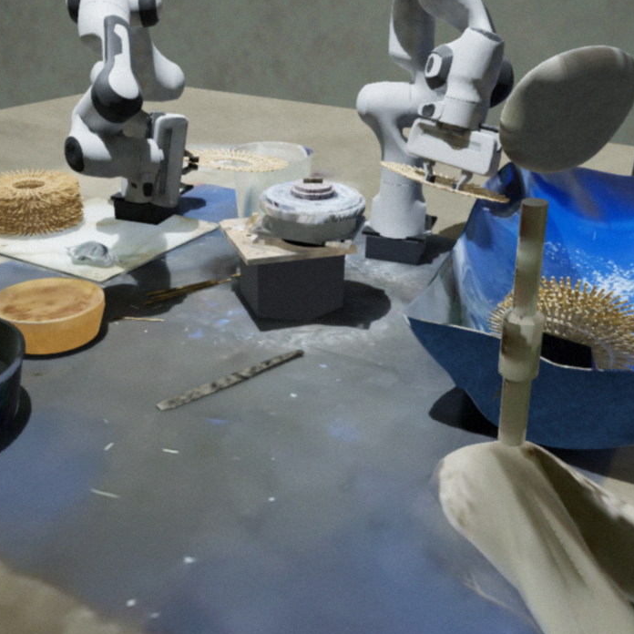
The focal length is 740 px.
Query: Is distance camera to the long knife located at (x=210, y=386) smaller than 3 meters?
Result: Yep.
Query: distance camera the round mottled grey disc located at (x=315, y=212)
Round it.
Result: 1.6 meters.
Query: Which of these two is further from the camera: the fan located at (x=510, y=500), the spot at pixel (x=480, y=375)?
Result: The spot at pixel (x=480, y=375).
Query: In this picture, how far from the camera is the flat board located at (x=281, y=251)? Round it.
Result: 1.6 meters.
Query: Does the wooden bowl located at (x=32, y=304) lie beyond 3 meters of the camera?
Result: Nope.
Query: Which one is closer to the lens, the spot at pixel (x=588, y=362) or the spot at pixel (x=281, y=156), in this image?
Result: The spot at pixel (x=588, y=362).
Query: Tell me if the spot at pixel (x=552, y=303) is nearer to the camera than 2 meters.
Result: Yep.
